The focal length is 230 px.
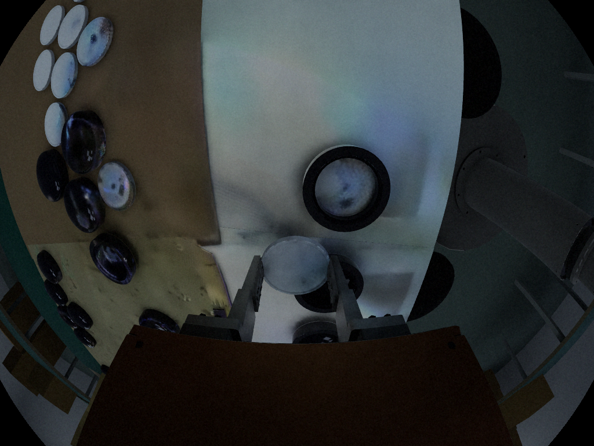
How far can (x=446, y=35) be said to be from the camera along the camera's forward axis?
115 millimetres

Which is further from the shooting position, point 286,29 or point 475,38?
point 475,38

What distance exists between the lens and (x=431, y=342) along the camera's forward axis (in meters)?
0.078

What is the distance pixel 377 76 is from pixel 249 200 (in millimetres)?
139

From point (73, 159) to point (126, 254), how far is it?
111mm

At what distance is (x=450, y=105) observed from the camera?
0.144 metres

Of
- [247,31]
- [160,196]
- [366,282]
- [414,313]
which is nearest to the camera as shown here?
[247,31]

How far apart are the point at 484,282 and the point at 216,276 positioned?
6.009ft

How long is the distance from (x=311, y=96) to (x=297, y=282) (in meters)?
0.135

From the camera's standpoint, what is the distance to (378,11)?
113mm

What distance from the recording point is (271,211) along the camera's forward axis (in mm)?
189

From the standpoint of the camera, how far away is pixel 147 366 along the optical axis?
66mm

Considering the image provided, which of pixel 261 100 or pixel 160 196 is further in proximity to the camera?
pixel 160 196

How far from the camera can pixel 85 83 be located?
12.5 centimetres

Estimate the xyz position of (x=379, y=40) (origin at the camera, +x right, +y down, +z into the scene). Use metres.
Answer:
(0.061, -0.133, 0.125)

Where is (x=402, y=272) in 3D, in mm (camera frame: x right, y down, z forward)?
(109, 51, 220)

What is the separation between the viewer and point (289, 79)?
14.2 centimetres
